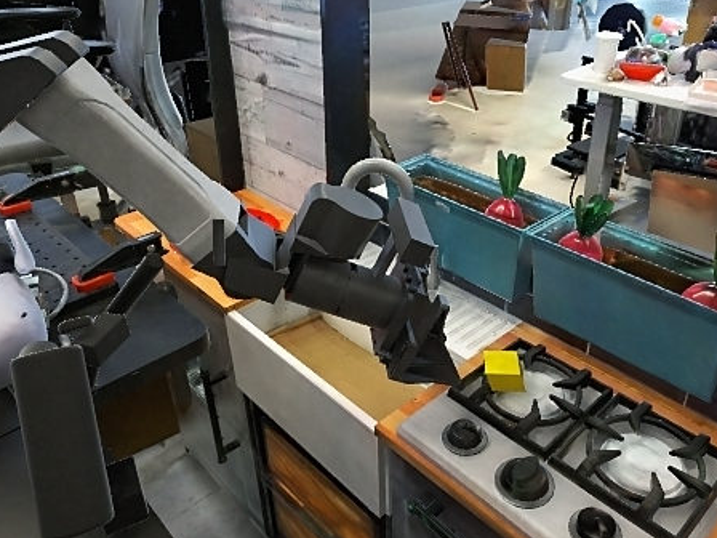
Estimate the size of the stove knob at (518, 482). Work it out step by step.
Physical size ≈ 4.7 cm
Edges: (504, 490), (545, 469)
Size in the image = √((545 - 504)² + (490 - 469)²) = 46 px
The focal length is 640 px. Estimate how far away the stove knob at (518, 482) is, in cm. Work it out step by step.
Distance from the camera = focal length × physical size / size in the image = 640 × 4.7 / 46 = 65.4 cm
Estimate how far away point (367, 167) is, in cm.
84.9
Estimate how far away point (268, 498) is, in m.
1.144
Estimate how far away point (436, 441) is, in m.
0.692
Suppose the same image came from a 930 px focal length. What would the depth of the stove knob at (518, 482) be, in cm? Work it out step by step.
Distance from the camera = focal length × physical size / size in the image = 930 × 4.7 / 46 = 95.0 cm
